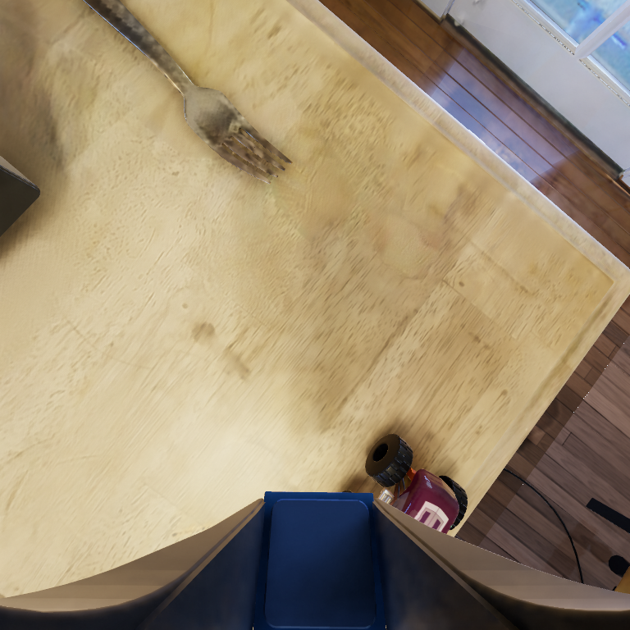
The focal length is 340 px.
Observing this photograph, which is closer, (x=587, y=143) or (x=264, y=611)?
(x=264, y=611)

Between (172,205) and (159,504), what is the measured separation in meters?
0.170

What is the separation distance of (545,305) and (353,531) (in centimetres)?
19.3

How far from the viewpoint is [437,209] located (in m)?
0.209

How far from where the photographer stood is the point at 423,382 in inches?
8.14

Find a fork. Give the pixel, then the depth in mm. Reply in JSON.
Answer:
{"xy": [201, 102], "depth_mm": 194}

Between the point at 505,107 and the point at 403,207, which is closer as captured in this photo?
the point at 403,207

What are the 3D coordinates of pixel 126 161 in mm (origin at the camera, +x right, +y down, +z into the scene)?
(-107, -87, 194)

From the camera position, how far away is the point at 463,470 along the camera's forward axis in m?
0.208

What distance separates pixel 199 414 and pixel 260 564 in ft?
0.388

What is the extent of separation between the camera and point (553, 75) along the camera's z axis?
3.595ft

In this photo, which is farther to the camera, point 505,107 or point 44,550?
point 505,107

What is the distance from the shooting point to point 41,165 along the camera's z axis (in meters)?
0.190

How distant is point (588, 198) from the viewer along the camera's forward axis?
3.952 ft

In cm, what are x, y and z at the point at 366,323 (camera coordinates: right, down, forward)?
(3.1, 0.5, 20.4)

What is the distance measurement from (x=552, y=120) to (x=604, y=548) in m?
1.498

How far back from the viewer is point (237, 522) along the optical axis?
73 millimetres

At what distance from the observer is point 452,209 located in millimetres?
210
